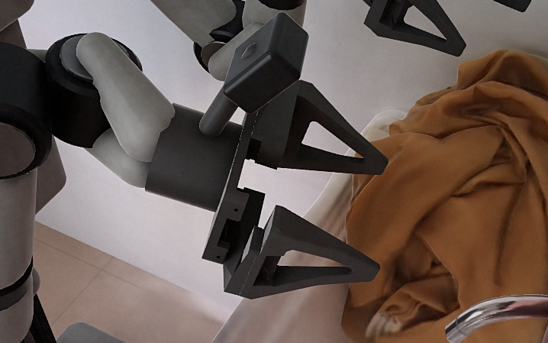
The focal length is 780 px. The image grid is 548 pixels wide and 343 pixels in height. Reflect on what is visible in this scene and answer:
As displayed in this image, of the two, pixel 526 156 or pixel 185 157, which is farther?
pixel 526 156

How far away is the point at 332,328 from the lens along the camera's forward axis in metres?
1.053

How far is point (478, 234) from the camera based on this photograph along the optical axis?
925 millimetres

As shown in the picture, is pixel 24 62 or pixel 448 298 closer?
pixel 24 62

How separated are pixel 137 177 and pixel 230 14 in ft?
1.593

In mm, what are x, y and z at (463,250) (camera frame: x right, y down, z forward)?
(229, 96, 928)

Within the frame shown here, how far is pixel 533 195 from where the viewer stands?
0.920 m

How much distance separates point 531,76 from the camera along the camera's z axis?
1.022 m

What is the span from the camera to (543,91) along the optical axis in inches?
39.44

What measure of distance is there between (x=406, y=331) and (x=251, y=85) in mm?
655

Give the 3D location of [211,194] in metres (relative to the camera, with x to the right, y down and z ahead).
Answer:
(-0.037, 0.014, 0.464)

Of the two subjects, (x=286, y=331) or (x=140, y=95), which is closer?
(x=140, y=95)

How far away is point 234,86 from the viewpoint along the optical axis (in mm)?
413

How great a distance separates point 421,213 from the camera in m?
0.953

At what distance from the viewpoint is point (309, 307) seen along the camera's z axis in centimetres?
101.8

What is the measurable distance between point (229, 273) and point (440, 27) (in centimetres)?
28.9

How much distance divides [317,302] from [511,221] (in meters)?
0.277
